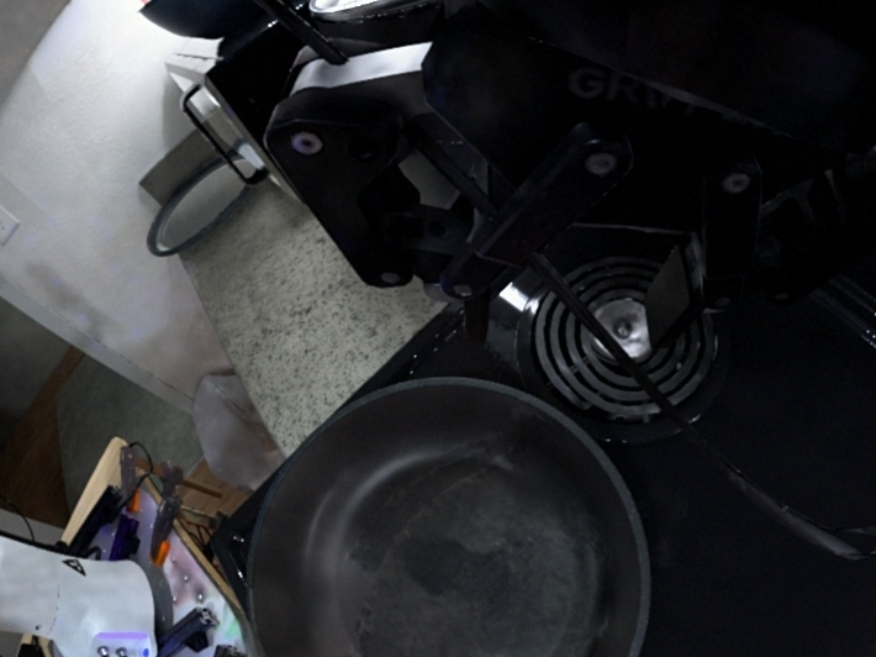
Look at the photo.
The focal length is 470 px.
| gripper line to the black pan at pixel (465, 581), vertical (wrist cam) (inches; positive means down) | 4.3 |
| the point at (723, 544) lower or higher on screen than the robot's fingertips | lower |
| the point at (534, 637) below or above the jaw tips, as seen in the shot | below |
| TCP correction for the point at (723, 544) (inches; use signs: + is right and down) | 5.5, 3.8 |
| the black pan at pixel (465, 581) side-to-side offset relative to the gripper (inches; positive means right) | -1.6 |
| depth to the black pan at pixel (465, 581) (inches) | 11.9 |
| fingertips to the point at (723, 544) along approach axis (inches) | 5.8 |
